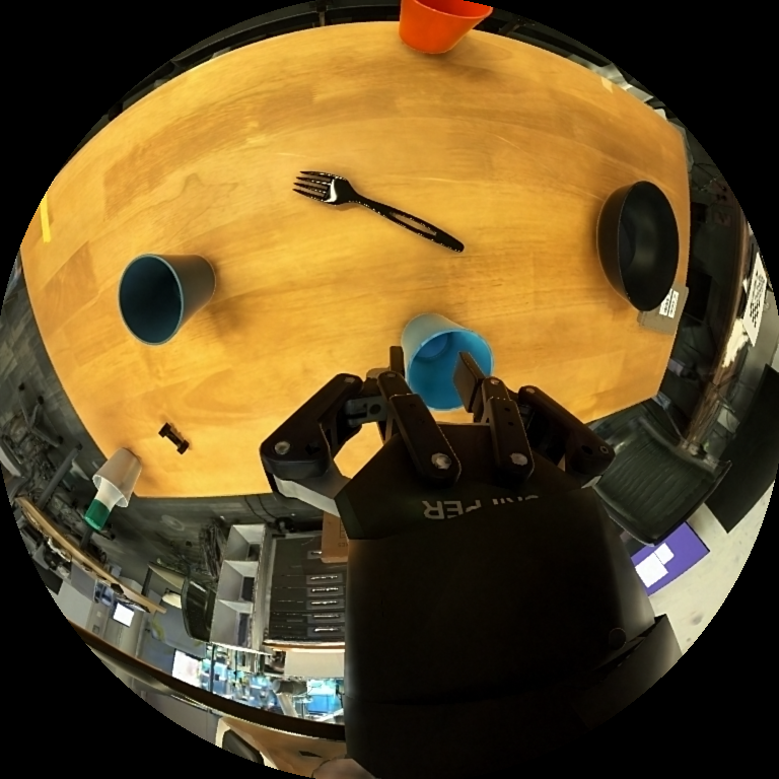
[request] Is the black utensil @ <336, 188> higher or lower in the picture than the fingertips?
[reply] In the picture, the black utensil @ <336, 188> appears higher than the fingertips.
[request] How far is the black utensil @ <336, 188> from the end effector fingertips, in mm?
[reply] About 176 mm.
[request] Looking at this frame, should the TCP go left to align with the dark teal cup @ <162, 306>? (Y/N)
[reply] Y
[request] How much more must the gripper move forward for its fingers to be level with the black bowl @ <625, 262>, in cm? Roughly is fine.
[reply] Looks like 16 cm.
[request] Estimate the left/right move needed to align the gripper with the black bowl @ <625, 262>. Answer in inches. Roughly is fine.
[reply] 13 in right or so.
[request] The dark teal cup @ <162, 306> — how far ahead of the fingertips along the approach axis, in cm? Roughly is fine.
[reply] Roughly 6 cm ahead of the tips.
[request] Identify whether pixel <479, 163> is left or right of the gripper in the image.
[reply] I'd say right.
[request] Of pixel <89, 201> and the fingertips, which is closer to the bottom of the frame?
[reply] The fingertips are nearer the bottom of the frame than pixel <89, 201>.
